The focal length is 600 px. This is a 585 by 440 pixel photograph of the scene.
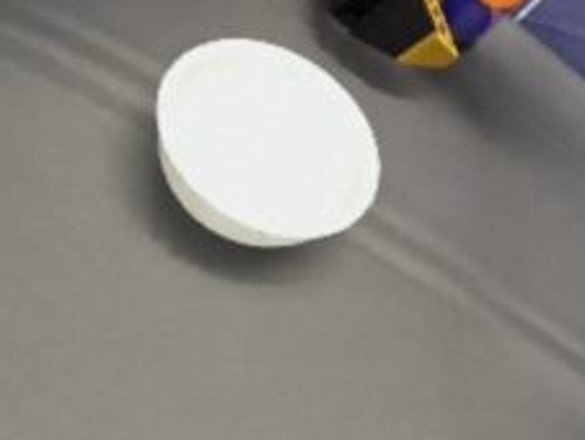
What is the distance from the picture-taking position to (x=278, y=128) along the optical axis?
0.33 metres

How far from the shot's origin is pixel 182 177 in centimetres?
24.4

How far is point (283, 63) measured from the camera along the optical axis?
0.31 meters

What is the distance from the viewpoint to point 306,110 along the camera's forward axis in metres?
0.33

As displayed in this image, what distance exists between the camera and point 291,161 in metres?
0.33

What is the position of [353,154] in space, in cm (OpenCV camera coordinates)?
(3.1, -3.4, 31.0)

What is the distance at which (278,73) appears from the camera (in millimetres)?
315

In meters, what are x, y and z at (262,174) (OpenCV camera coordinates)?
(-0.016, -0.024, 0.324)

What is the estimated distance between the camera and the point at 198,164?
12.10 inches

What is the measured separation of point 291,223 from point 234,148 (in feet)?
0.17

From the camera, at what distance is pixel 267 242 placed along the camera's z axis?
0.870 feet
